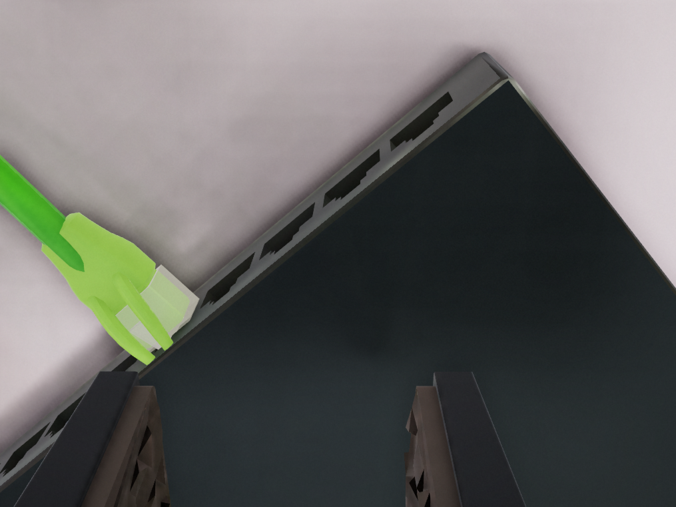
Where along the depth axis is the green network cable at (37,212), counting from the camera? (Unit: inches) Roughly 4.4 inches.
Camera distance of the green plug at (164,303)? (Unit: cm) 11.9 centimeters.
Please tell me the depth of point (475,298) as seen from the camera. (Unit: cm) Looks like 11.1 centimeters.
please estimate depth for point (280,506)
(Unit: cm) I'd say 13.0 centimeters.
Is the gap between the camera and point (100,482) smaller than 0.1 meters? Yes.
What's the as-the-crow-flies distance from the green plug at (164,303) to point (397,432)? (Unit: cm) Around 4.6 centimeters, point to point.
